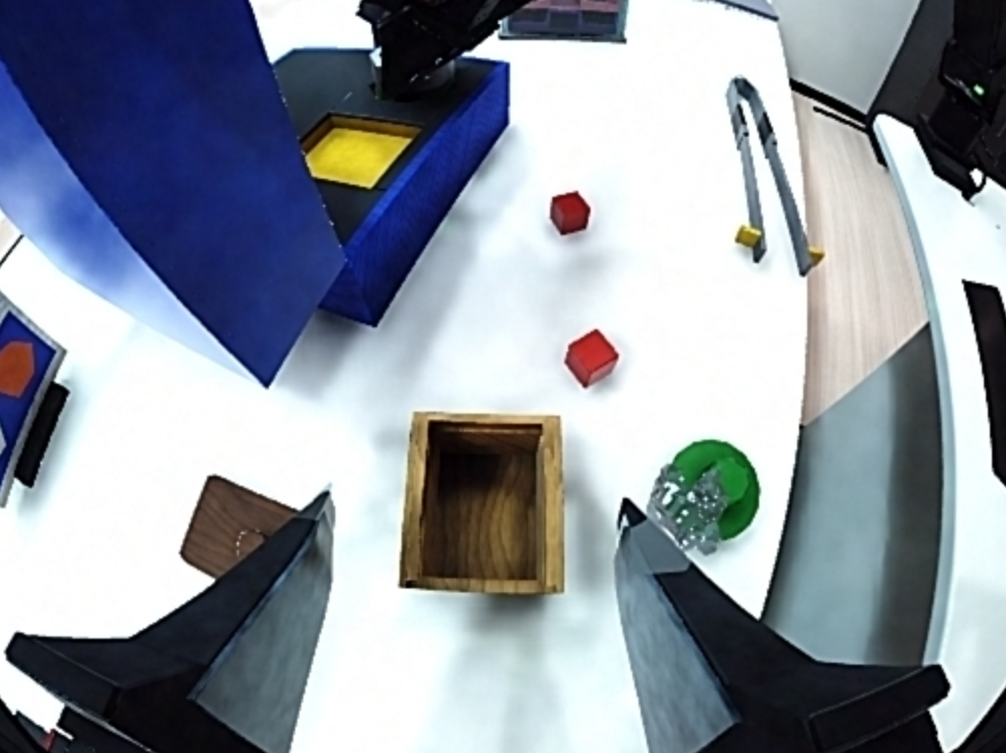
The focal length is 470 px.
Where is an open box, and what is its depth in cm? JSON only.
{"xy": [470, 505], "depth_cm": 15.6}
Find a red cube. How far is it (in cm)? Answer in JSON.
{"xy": [585, 364], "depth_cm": 17.3}
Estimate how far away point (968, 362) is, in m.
0.199
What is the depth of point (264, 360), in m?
0.127
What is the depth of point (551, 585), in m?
0.116
